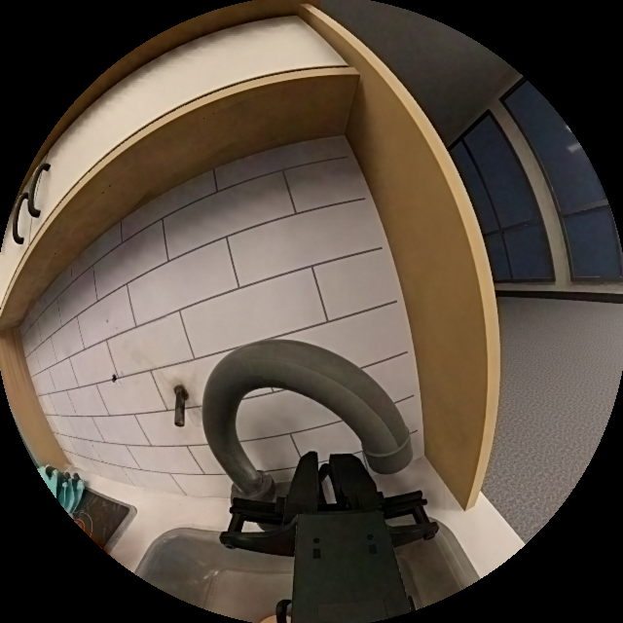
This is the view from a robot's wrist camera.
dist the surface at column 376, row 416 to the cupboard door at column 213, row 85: 0.184 m.
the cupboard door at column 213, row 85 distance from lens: 0.066 m.
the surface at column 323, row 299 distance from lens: 0.140 m.
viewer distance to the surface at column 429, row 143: 0.060 m.
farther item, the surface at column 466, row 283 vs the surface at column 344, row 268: The surface at column 344, row 268.
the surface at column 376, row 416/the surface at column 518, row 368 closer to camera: The surface at column 376, row 416.
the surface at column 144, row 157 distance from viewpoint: 0.083 m.
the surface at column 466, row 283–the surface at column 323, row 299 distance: 0.087 m.
